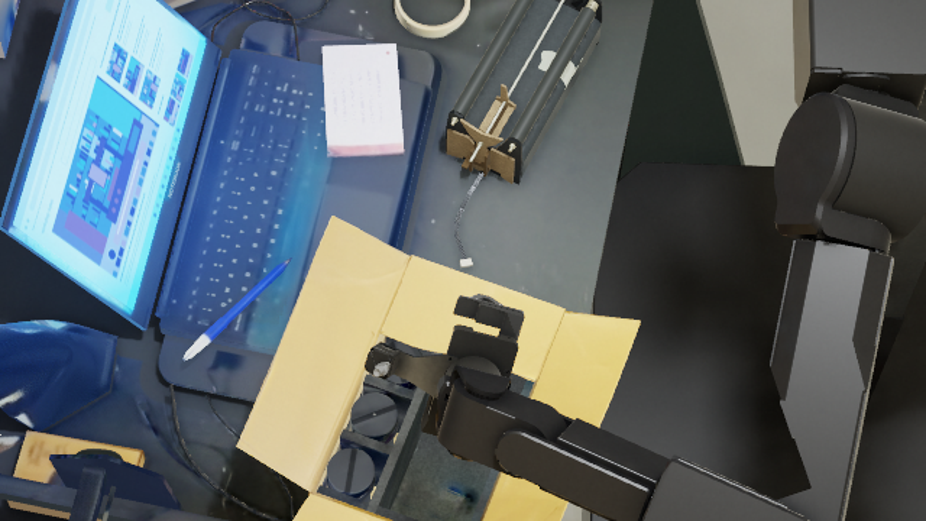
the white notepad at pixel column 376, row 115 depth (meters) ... 2.9
